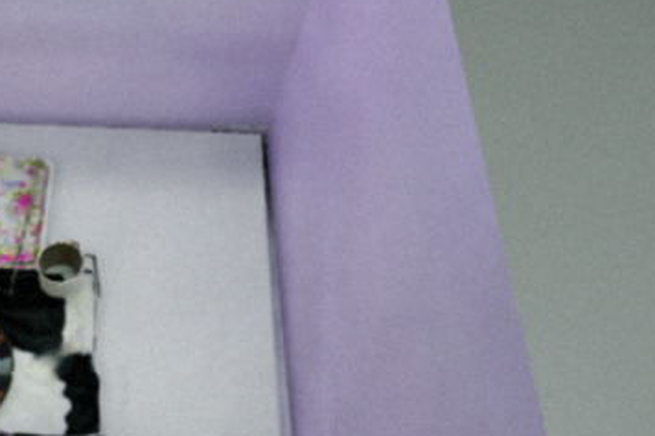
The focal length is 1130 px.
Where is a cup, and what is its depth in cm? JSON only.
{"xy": [70, 249], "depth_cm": 192.6}
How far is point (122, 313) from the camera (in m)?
1.965
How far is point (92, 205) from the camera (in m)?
2.062
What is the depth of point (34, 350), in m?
1.882
